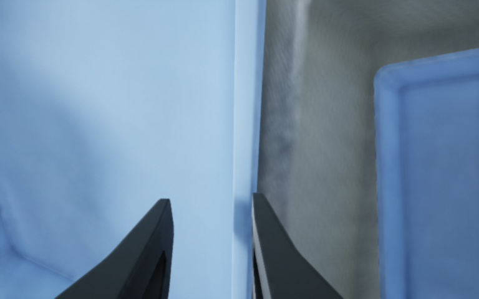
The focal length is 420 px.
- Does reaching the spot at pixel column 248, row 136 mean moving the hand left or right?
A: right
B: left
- A
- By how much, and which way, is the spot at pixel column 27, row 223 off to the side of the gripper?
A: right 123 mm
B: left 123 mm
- B
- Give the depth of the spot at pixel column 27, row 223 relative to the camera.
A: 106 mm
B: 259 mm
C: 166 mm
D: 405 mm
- B
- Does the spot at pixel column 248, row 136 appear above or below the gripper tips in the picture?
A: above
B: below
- A
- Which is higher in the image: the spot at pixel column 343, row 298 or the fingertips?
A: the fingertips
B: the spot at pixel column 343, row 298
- A
